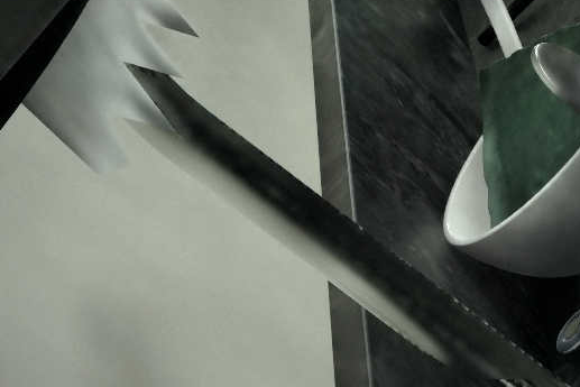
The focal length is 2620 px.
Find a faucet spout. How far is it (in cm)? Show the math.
Pixel: (348, 256)
Edges: (311, 268), (349, 218)
Size in pixels = sqrt((349 - 311)^2 + (268 - 218)^2) = 63 px
Real size ≈ 1.7 cm
Distance from the camera = focal length * real size / size in pixels = 2620 * 1.7 / 63 = 70.7 cm
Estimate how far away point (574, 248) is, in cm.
100.8
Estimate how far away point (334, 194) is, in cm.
101.9
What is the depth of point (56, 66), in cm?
40.2
